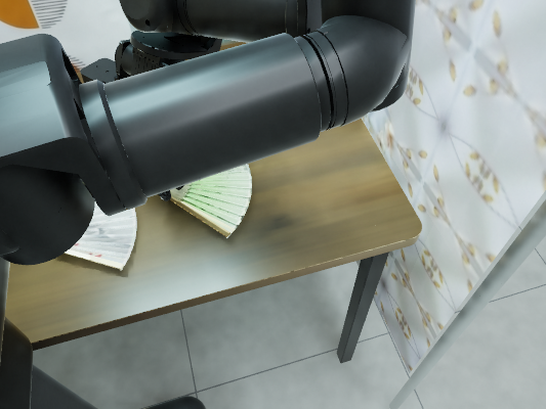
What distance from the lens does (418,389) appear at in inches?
51.98

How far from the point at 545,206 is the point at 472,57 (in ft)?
0.65

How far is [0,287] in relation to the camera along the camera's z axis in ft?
1.32

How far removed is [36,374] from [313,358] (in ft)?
3.00

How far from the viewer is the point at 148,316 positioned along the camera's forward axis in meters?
0.71

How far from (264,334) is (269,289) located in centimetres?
15.1

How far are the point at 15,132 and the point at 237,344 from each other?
1252mm

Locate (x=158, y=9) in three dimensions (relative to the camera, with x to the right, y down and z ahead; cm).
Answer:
(-11.9, -20.2, 48.3)

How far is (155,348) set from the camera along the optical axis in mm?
1413

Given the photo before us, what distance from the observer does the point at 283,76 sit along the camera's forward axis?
0.32 meters

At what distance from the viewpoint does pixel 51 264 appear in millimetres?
746

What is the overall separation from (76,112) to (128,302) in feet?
1.62

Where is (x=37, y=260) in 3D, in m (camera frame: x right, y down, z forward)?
(-0.172, 0.041, 0.344)

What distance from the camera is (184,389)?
1341mm

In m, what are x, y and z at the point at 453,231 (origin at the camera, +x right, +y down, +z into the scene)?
(0.280, 0.042, 0.716)

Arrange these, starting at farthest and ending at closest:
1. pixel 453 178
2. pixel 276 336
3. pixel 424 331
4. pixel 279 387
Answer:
pixel 276 336
pixel 279 387
pixel 424 331
pixel 453 178

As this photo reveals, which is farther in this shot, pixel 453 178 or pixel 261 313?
pixel 261 313

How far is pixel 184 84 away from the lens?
308 mm

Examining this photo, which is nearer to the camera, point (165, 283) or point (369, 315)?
point (165, 283)

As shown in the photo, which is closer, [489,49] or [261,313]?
[489,49]

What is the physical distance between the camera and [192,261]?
0.74m

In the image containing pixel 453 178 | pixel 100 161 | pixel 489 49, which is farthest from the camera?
pixel 453 178

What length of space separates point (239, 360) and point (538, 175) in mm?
1082
